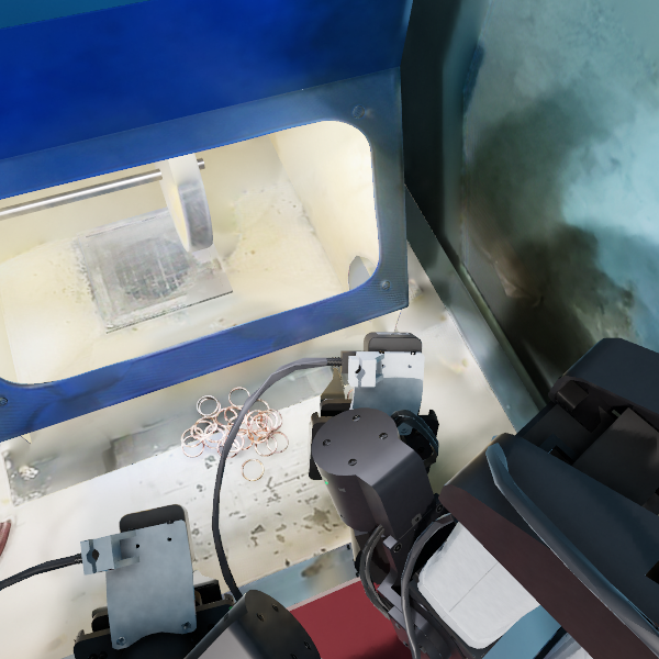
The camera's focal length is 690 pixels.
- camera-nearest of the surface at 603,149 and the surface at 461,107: the surface at 603,149
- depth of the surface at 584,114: 52.0 cm
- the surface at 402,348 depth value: 52.1 cm
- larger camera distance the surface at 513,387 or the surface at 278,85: the surface at 513,387
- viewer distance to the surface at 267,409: 64.0 cm
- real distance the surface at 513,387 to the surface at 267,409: 24.0 cm
